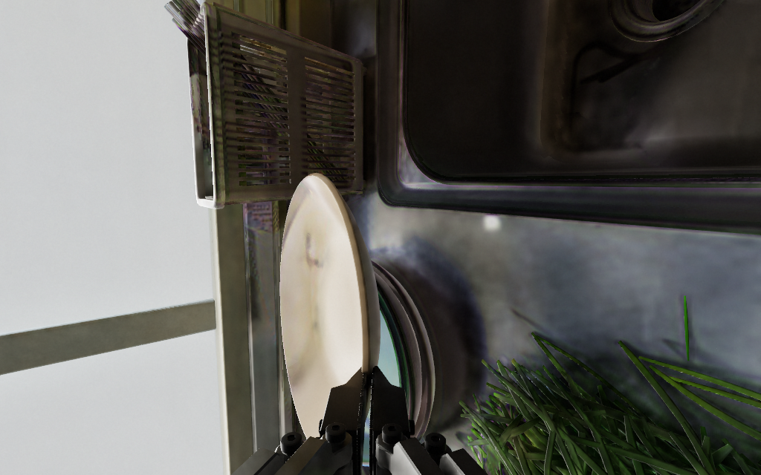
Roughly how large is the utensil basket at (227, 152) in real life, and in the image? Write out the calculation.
True size ≈ 15.6 cm
Opposite edges: (274, 26), (285, 200)
Size in the image = √((285 − 274)² + (200 − 26)²) = 174 px
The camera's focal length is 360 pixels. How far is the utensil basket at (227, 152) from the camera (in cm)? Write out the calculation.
Distance = focal length × true size / size in the image = 360 × 15.6 / 174 = 32.3 cm
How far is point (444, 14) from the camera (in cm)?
36.8
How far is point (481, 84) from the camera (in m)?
0.410
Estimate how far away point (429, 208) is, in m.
0.329
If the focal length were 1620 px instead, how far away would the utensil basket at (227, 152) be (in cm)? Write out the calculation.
Distance = focal length × true size / size in the image = 1620 × 15.6 / 174 = 145.2 cm
